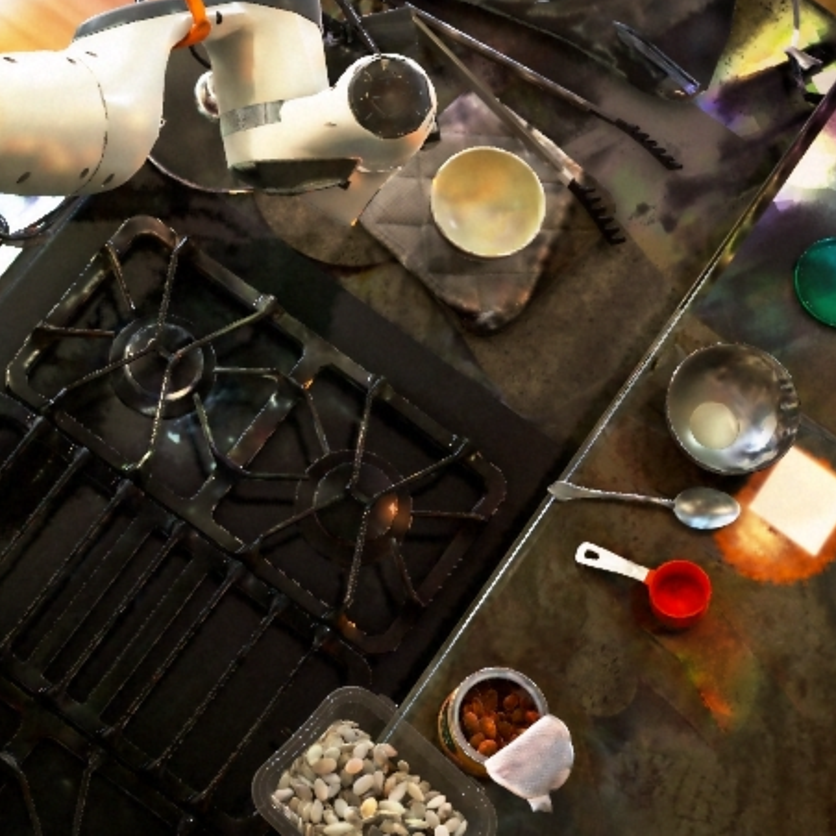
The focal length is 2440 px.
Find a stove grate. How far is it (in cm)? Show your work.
Pixel: (8, 663)
Edge pixels: (50, 707), (188, 523)
Span in pixels = sqrt((188 - 50)^2 + (707 - 523)^2) = 230 px
Actual span ≈ 21.1 cm
Distance from the camera = focal length * actual span / span in pixels = 2440 * 21.1 / 230 = 223.8 cm
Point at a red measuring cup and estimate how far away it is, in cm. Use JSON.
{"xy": [670, 592], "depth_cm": 217.7}
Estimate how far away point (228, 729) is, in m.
2.271
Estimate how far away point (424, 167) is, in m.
2.441
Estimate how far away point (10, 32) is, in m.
3.420
